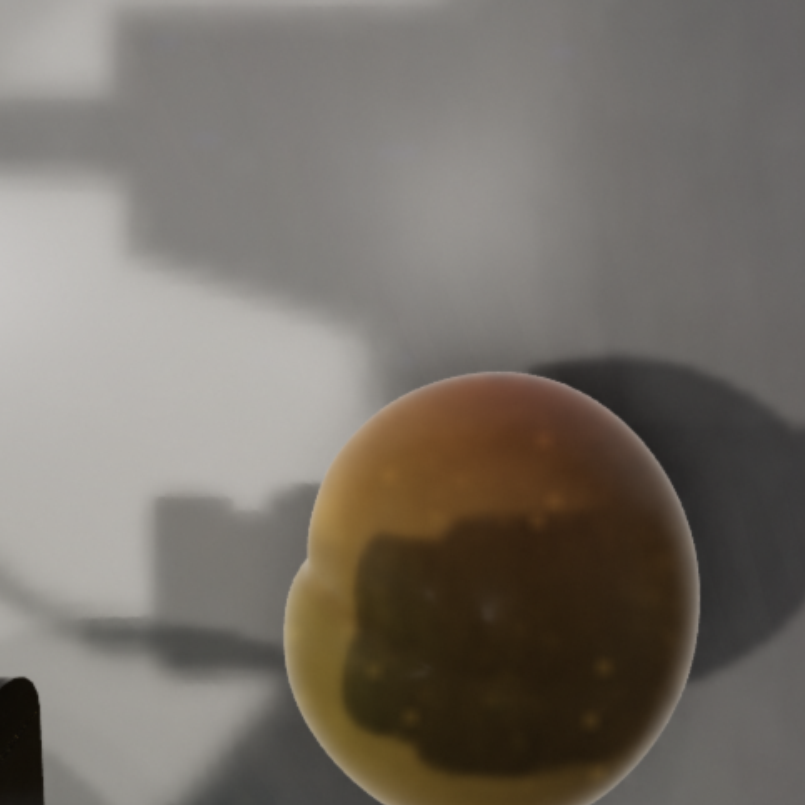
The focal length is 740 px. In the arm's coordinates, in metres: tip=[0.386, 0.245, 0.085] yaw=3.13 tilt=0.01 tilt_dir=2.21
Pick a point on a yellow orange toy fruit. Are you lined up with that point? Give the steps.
Yellow orange toy fruit: at (479, 660)
Where the gripper would land: (501, 646)
Gap right in the image ~ -0.002 m
Gap up in the image ~ -0.002 m
Image right, in the arm's axes = (cos(yaw), sin(yaw)) = (cos(3.13), sin(3.13)) = (-1.000, 0.012)
Image up, in the arm's axes = (-sin(yaw), cos(yaw)) = (-0.012, -1.000)
Move = gap right * image right + gap up * image up = -0.002 * (-1.000, 0.012) + (-0.002) * (-0.012, -1.000) = (0.002, 0.002) m
Goal = tip + move = (0.386, 0.245) + (0.002, 0.002) = (0.388, 0.247) m
Distance to move = sqrt(0.002**2 + 0.002**2) = 0.003 m
Lined up (within 0.02 m)? 0.003 < 0.02, so yes
